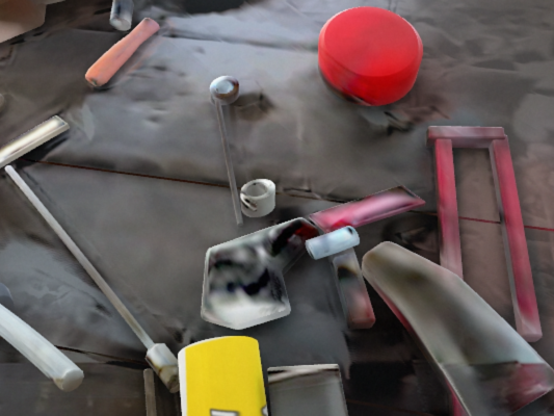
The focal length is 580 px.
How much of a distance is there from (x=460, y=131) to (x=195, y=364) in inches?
11.98

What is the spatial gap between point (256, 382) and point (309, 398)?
36 millimetres

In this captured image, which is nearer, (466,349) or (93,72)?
(466,349)

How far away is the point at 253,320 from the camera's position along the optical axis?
424 millimetres

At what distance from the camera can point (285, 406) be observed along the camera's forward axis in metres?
0.365

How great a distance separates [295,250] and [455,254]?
0.125 m

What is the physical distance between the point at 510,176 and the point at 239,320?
25.7 centimetres

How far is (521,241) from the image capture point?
1.513 feet

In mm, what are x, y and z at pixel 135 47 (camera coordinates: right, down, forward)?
(-142, -162, 579)

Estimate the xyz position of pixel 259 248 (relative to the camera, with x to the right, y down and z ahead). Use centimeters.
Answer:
(-1.4, 3.1, 44.4)

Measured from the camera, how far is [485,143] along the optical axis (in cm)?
51.4

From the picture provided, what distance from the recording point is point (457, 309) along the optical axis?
420 mm

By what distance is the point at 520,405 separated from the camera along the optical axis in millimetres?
388

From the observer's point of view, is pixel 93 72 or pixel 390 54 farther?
pixel 93 72

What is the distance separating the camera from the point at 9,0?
0.559 metres

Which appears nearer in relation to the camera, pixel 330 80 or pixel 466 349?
pixel 466 349

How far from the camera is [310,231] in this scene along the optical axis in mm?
454
